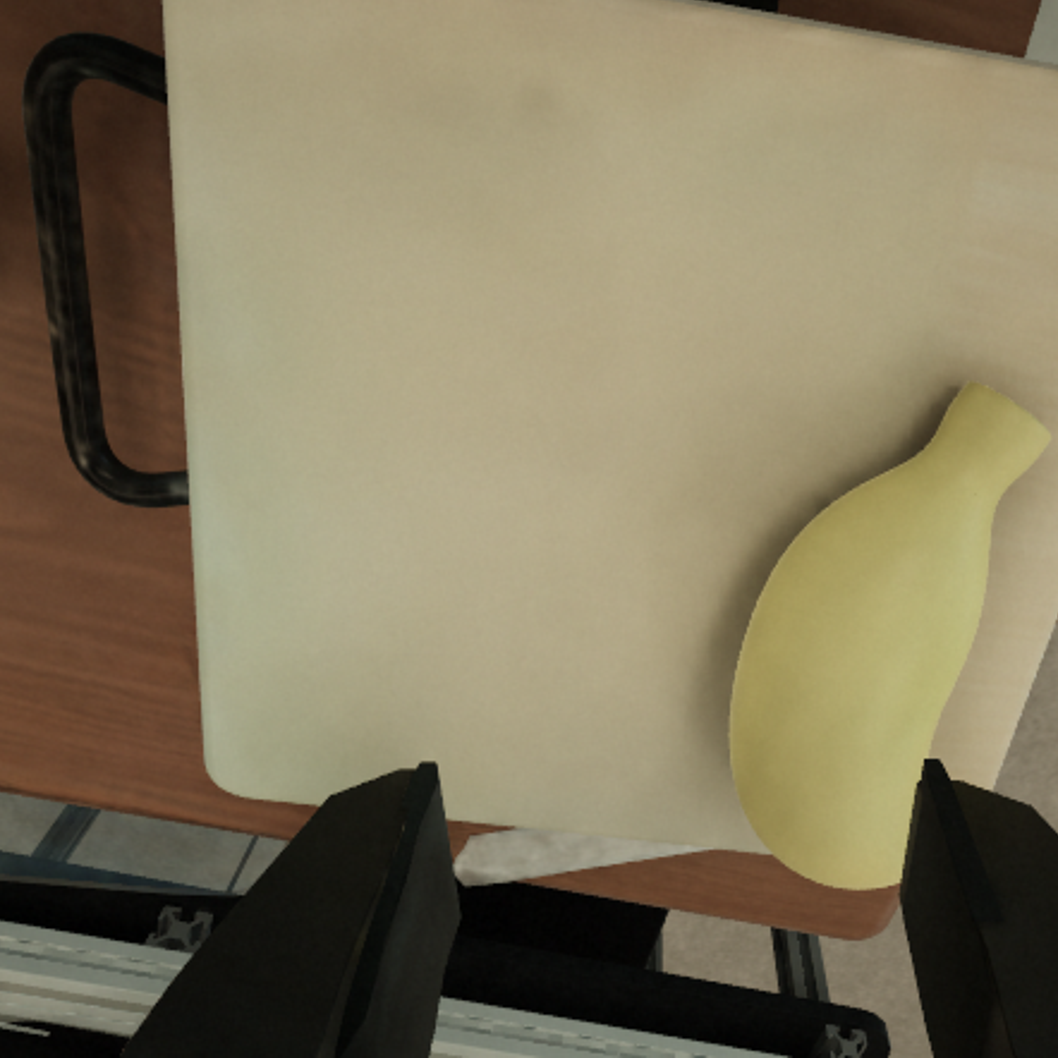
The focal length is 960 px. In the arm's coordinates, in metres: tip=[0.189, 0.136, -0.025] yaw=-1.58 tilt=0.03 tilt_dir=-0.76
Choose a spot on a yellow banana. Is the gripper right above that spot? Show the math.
Yellow banana: at (836, 721)
Spot straight below the gripper: (671, 559)
Offset right in the image ~ 0.023 m
Offset up in the image ~ -0.010 m
Image right, in the arm's axes = (cos(yaw), sin(yaw)) = (cos(-1.58), sin(-1.58)) = (-0.009, -1.000)
Image up, in the arm's axes = (-sin(yaw), cos(yaw)) = (1.000, -0.009)
Move = offset right * image right + offset up * image up = 0.023 * (-0.009, -1.000) + (-0.010) * (1.000, -0.009) = (-0.010, -0.023) m
Goal = tip + move = (0.189, 0.136) + (-0.010, -0.023) = (0.179, 0.113) m
Distance to move = sqrt((-0.010)**2 + (-0.023)**2) = 0.025 m
Lined up (within 0.02 m)? 0.025 >= 0.02, so no
